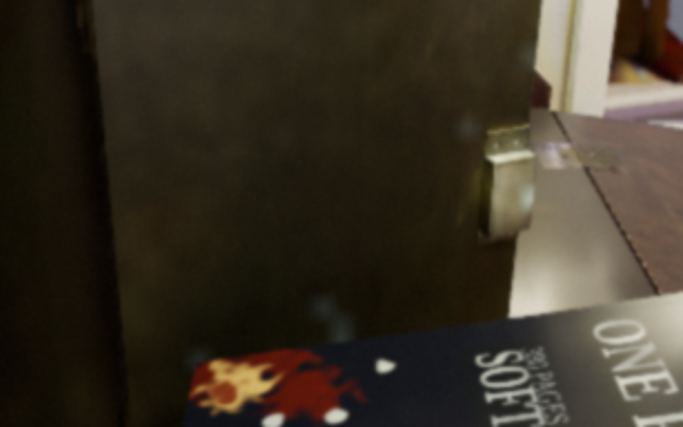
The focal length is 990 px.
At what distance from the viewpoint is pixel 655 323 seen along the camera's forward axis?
285mm

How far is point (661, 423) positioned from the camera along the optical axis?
248mm

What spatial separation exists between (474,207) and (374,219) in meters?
0.041

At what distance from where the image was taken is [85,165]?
311 mm

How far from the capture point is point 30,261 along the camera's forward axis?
32.6 cm

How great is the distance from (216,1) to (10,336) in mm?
139

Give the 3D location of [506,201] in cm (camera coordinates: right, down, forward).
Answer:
(5.9, -0.5, 35.6)

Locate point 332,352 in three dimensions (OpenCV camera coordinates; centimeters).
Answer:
(-0.3, 4.1, 29.8)

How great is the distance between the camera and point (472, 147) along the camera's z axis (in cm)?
34.9

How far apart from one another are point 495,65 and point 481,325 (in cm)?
9.3

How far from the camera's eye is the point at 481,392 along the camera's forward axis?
0.270 metres

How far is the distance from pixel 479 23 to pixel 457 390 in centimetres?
12.5

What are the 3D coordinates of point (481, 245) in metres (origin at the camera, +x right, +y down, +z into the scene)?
(0.052, 0.012, 0.371)

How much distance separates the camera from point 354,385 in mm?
281

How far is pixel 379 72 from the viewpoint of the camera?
1.047 feet

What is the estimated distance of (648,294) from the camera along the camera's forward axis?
0.515 metres
